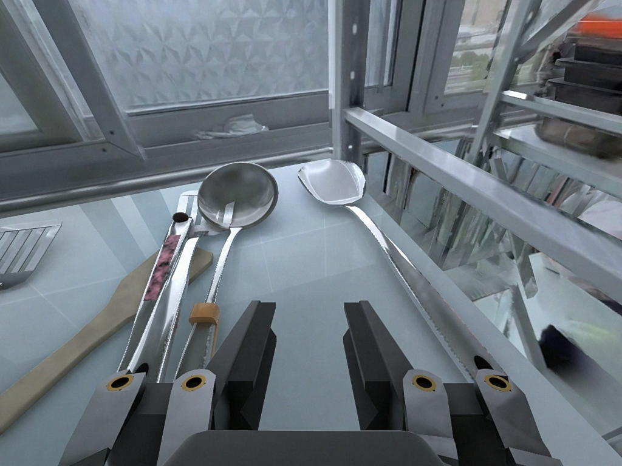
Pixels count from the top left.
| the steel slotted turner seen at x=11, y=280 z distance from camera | 293 mm |
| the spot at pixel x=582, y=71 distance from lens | 497 mm |
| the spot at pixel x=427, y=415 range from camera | 63 mm |
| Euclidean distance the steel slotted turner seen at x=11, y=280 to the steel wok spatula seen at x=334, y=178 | 404 mm |
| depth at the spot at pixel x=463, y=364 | 187 mm |
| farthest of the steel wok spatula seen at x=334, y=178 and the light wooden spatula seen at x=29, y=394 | the steel wok spatula |
